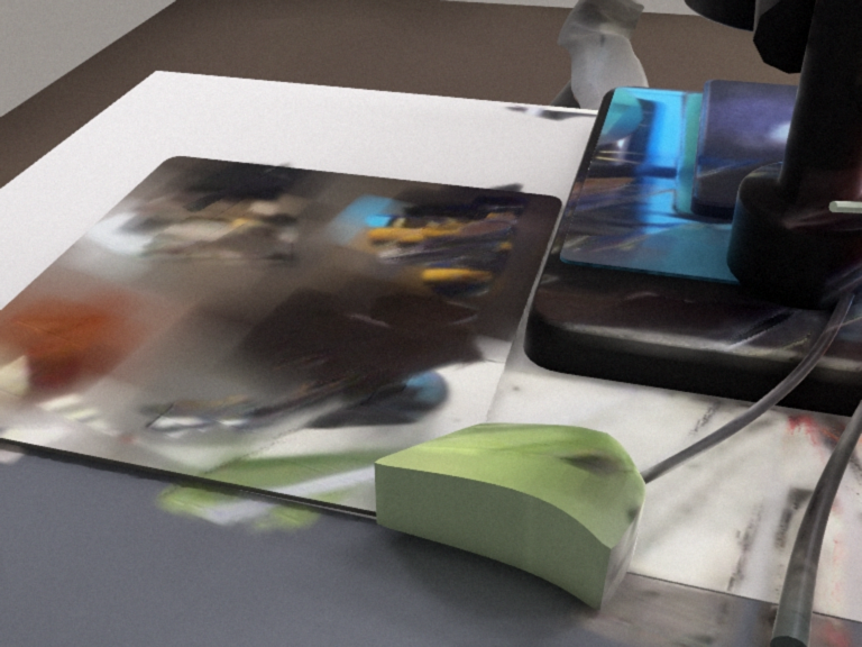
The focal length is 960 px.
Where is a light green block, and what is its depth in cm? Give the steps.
Location: (574, 534)
Edge pixels: (412, 447), (637, 535)
Size in the image = √((637 − 412)² + (535 − 447)²) = 242 px
Actual size ≈ 8.7 cm
Distance = focal length × actual size ÷ size in the image = 960 × 8.7 ÷ 242 = 34.5 cm
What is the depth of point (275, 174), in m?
0.61
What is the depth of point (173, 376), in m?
0.45
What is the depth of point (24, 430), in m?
0.42
